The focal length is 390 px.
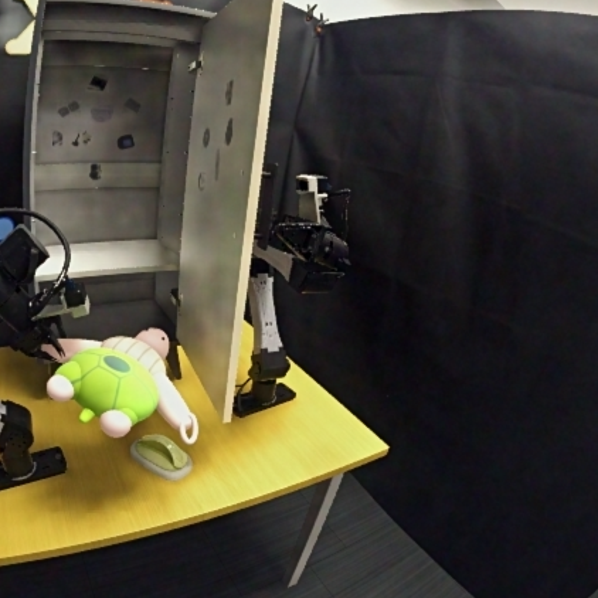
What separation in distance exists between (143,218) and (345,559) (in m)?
1.462

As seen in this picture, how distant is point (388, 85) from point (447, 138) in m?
0.339

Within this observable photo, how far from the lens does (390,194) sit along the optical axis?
4.521ft

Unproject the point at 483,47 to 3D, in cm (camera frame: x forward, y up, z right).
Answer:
(107.4, 88.1, 66.1)

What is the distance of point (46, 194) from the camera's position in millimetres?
891

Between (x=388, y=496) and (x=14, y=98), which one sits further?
(x=388, y=496)

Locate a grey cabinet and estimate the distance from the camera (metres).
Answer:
(160, 115), 1.006 metres

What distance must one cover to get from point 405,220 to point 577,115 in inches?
27.93

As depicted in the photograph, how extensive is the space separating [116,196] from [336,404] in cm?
86.3

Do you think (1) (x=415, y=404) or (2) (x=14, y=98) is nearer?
(2) (x=14, y=98)

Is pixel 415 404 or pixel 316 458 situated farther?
pixel 415 404

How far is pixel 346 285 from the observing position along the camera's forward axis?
1.615 meters

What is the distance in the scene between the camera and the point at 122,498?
1.980ft

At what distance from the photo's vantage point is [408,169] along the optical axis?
1.315m

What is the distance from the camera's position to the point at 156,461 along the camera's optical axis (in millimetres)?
687

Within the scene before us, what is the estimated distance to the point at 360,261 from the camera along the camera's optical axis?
1.533 metres

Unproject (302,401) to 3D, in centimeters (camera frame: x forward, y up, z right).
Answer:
(104.1, -27.9, 1.2)

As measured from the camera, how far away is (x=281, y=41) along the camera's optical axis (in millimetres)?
1401
